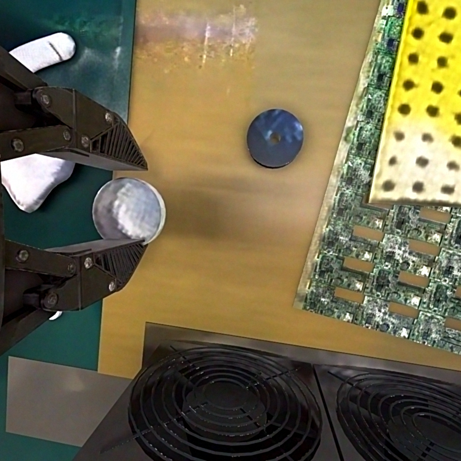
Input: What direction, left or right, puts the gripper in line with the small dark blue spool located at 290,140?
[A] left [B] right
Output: B
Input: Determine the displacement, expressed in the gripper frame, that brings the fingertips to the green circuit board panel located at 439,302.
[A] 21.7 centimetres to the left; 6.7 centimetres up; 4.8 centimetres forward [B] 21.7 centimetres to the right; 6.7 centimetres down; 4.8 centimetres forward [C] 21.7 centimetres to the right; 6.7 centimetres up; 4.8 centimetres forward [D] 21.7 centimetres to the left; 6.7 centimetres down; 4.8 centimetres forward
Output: B
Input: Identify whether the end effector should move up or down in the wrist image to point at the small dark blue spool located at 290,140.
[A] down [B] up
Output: B
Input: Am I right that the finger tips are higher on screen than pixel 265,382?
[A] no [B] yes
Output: B
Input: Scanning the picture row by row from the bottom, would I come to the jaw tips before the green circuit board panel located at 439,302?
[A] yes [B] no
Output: B
